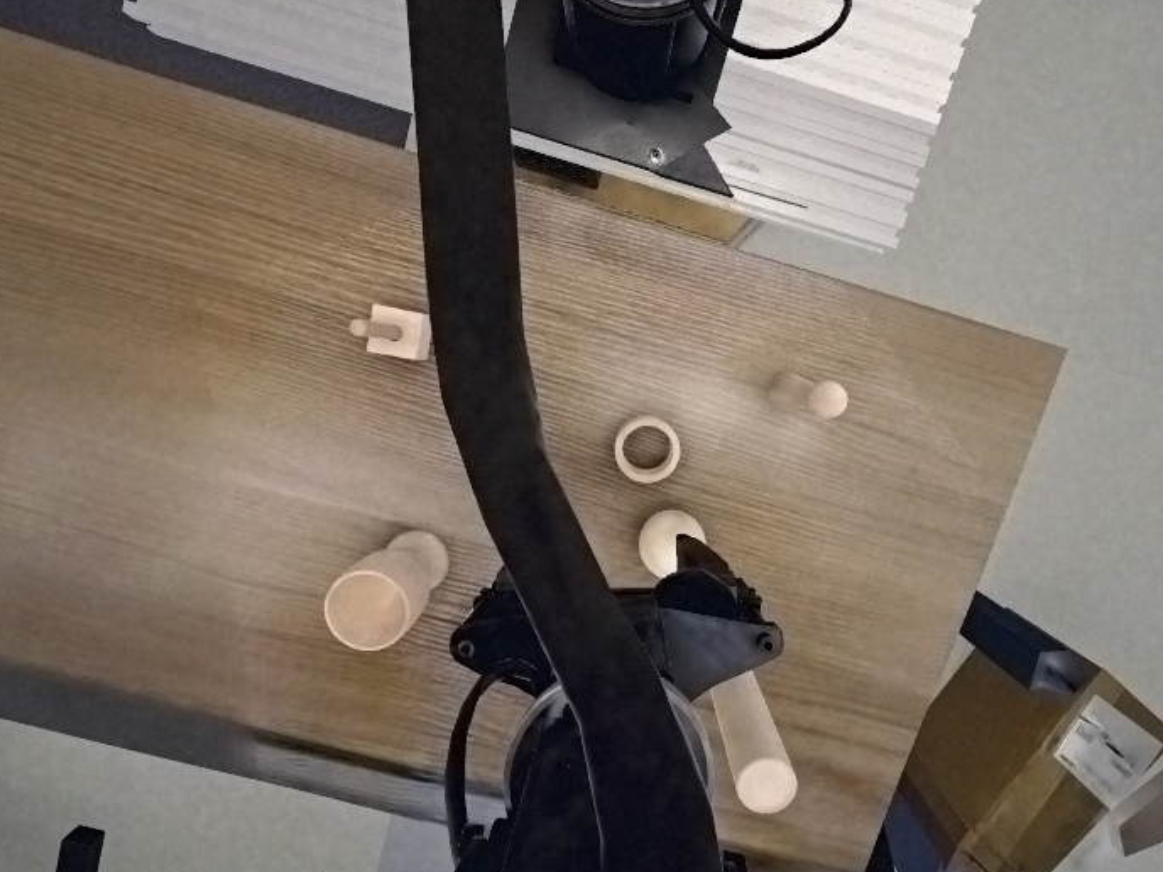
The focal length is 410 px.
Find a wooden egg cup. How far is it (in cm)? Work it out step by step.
Location: (389, 575)
Endpoints: (360, 560), (417, 617)
Size in the image = √((417 − 360)² + (617 − 560)²) = 81 px
True size ≈ 4.4 cm
Depth = focal length × true size ÷ size in the image = 410 × 4.4 ÷ 81 = 22.3 cm
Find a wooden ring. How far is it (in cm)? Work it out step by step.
Location: (649, 477)
Endpoints: (647, 416), (647, 483)
Size in the image = 483 − 416 = 67 px
True size ≈ 4.2 cm
Depth = focal length × true size ÷ size in the image = 410 × 4.2 ÷ 67 = 25.7 cm
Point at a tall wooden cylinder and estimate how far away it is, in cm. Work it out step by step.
Location: (775, 773)
Endpoints: (726, 755), (778, 734)
Size in the image = √((778 − 726)² + (755 − 734)²) = 56 px
True size ≈ 2.9 cm
Depth = focal length × true size ÷ size in the image = 410 × 2.9 ÷ 56 = 21.2 cm
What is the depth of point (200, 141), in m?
0.251
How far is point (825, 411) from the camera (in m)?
0.211
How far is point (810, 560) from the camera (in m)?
0.280
